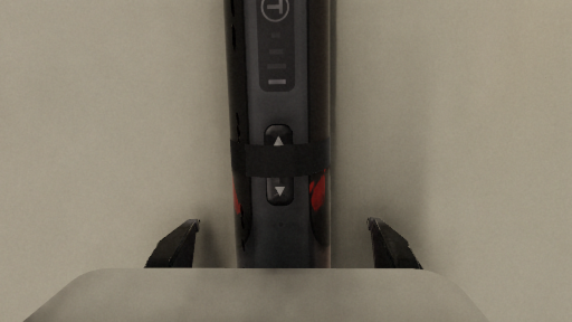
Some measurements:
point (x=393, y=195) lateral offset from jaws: 4 centimetres to the right
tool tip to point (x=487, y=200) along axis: 1 centimetre
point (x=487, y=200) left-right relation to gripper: right
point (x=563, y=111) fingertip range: 11 centimetres
